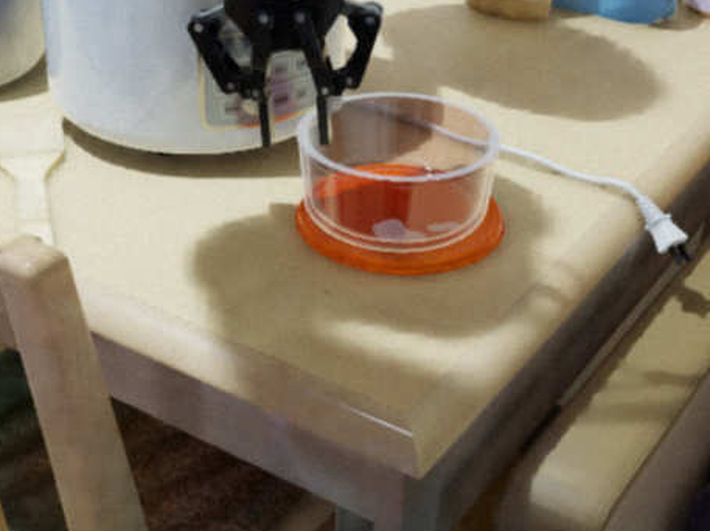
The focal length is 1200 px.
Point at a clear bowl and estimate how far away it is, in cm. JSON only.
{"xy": [421, 170], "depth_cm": 96.0}
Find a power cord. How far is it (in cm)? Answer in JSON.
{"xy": [671, 236], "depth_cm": 93.0}
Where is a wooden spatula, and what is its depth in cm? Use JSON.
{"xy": [24, 163], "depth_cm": 96.5}
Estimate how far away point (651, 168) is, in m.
1.008
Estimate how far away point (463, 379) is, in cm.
74.7
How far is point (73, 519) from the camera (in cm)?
79.7
